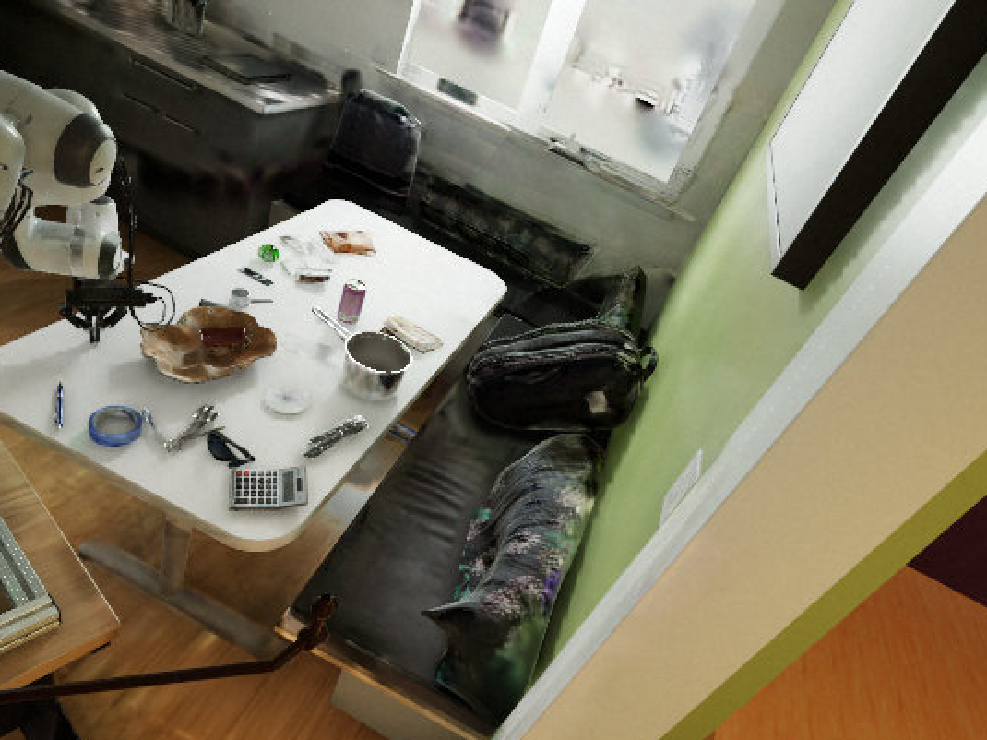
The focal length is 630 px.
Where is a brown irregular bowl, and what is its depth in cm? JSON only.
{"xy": [181, 364], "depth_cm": 144.7}
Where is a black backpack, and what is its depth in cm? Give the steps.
Position in the image: (583, 384)
Edges: (466, 375), (650, 375)
Size in the image = 650 − 466 = 184 px
Real size ≈ 58.0 cm
Depth = focal length × real size / size in the image = 630 × 58.0 / 184 = 198.6 cm
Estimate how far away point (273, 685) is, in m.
1.70
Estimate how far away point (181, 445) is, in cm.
129.5
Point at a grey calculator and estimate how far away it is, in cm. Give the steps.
Position in the image: (262, 486)
Edges: (229, 489), (307, 489)
Size in the image = 307 − 229 = 78 px
Real size ≈ 14.8 cm
Depth = focal length × real size / size in the image = 630 × 14.8 / 78 = 119.5 cm
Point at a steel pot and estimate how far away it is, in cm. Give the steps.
Position in the image: (384, 364)
Edges: (343, 384), (363, 332)
Size in the image = √((363 − 343)² + (384 − 332)²) = 56 px
Real size ≈ 14.8 cm
Depth = focal length × real size / size in the image = 630 × 14.8 / 56 = 166.5 cm
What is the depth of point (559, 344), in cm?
196.5
